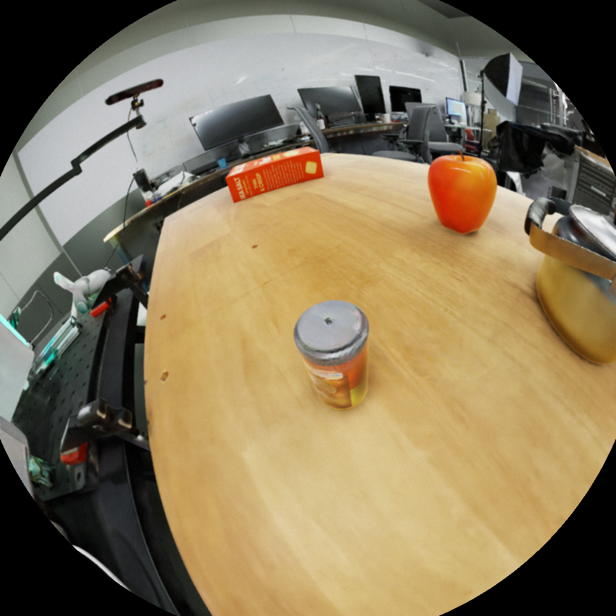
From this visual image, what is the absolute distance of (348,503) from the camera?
3.03 inches

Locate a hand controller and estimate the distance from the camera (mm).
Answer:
(83, 290), 277 mm

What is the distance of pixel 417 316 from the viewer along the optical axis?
14.2 cm

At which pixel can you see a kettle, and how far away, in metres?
[563, 274], 0.082 metres

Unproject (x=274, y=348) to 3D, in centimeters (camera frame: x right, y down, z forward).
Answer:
(-2.2, 2.7, 15.0)

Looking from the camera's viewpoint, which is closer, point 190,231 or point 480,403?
point 480,403

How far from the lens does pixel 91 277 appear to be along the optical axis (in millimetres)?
298

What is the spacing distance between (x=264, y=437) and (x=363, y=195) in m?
0.330

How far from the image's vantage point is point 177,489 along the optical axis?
8.9 cm

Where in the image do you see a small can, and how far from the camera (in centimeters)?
(341, 355), 7.2 centimeters

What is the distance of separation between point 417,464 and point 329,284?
0.459 feet

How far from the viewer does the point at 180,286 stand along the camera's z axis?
240 millimetres

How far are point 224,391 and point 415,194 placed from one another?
34.0 cm

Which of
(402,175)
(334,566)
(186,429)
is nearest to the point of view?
(334,566)

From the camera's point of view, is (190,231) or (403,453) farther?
(190,231)

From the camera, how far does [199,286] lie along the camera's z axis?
0.229 m

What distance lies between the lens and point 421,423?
95 mm

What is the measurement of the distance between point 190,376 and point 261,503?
3.97 inches

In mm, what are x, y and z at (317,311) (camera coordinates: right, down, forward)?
(3, 1, 86)

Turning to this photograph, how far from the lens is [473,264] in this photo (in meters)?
0.162

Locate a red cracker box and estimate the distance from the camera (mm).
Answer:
(283, 169), 404 mm

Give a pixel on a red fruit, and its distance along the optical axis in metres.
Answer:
(469,204), 0.159 metres
